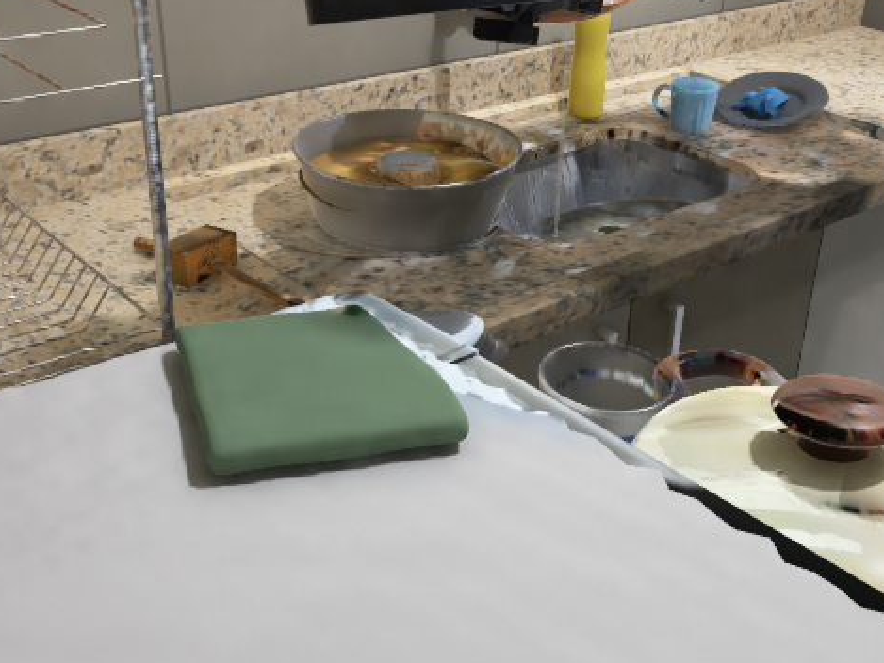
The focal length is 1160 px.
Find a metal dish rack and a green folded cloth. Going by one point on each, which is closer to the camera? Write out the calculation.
Metal dish rack: pixel (155, 177), depth ≈ 90.7 cm
Green folded cloth: pixel (362, 402), depth ≈ 51.3 cm
Comparison: 51.3 < 90.7
Answer: green folded cloth
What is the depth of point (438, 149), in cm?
156.5
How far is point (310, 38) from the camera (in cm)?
161.5
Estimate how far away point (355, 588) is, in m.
0.42
